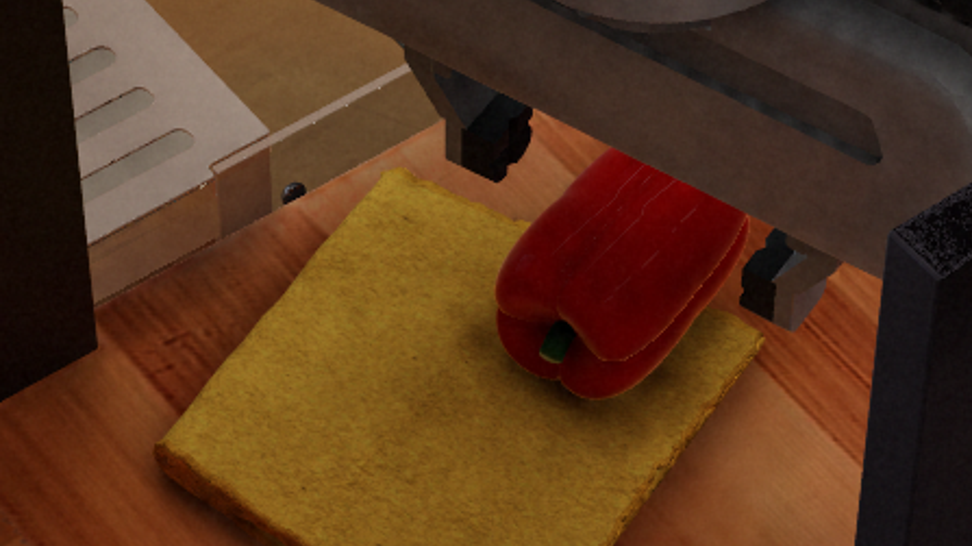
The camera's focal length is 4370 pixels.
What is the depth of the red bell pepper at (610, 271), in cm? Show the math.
True size ≈ 4.5 cm
Edges: (539, 215), (684, 330)
Size in the image = √((684 - 539)² + (330 - 215)²) = 185 px
Distance from the camera = focal length · true size / size in the image = 4370 · 4.5 / 185 = 106.3 cm
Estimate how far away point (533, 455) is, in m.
1.065
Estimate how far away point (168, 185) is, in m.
1.100
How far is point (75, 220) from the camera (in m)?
1.056
